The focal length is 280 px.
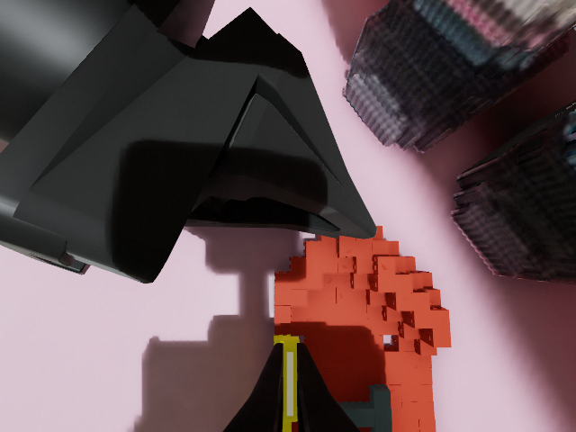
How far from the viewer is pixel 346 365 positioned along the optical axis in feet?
0.411

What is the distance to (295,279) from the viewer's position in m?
0.124

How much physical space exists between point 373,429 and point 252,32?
0.492 ft

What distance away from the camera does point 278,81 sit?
0.071 m

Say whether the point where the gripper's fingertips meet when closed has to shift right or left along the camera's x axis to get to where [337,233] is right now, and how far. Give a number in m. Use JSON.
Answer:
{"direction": "right", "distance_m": 0.020}

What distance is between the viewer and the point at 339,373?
0.125 metres

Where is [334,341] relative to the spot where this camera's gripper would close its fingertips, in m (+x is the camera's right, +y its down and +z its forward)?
(0.020, 0.000, 0.013)

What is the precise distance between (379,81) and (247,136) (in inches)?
3.92

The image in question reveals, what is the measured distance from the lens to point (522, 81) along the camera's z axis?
4.37 inches

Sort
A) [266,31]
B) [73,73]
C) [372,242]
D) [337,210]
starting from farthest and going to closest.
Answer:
1. [372,242]
2. [337,210]
3. [266,31]
4. [73,73]

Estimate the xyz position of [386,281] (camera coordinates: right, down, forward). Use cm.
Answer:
(4.0, 2.6, 11.4)

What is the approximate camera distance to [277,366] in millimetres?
92

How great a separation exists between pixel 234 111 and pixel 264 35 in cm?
2.6

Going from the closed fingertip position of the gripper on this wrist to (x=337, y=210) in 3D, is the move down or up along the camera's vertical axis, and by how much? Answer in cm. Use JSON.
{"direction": "up", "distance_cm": 5.7}

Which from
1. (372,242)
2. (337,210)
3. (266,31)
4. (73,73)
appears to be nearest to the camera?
(73,73)

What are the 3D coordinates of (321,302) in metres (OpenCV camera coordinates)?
(0.015, 0.039, 0.129)

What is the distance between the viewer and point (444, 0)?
0.344ft

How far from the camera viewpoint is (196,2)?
78mm

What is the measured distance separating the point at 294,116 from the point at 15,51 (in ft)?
0.191

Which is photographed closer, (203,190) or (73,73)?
(73,73)

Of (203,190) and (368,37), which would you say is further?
(368,37)

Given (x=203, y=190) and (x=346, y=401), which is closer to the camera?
(x=203, y=190)

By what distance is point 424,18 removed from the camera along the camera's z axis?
114 millimetres

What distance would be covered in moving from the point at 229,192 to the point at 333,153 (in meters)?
0.037

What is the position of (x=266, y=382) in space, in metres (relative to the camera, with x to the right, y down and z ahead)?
(-0.006, 0.049, 0.083)

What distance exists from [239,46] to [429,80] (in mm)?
92

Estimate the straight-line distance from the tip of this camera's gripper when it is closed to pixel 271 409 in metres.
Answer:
0.043
